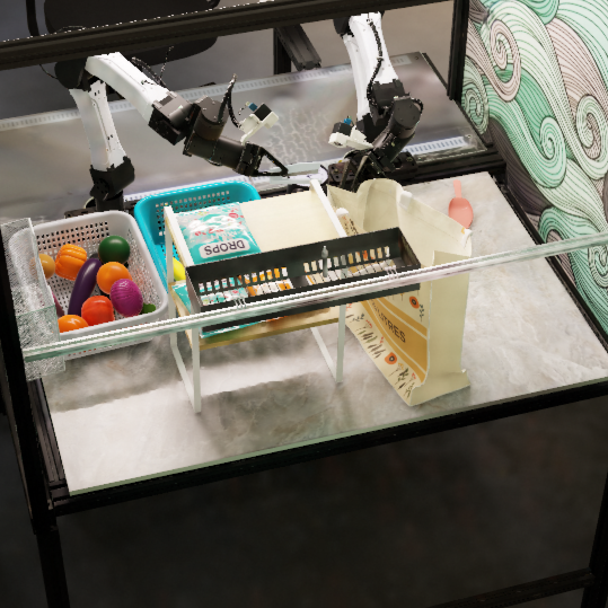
how far apart the pink scoop at (x=465, y=210) and the surface at (x=43, y=553)
(in metres) approximately 1.23 metres
Using depth, how far is the surface at (x=396, y=104) from the dark green round fruit at (x=106, y=249) in metres? approximately 0.67 metres
Along the viewing direction, how far away is the dark green round fruit at (x=106, y=249) in metres? approximately 3.14 metres
I'd like the distance from the camera to the purple onion at (x=128, y=304). (in metres) approximately 3.03 metres
Could you check which is nearer to the camera, the surface at (x=430, y=80) or the surface at (x=386, y=393)? the surface at (x=386, y=393)
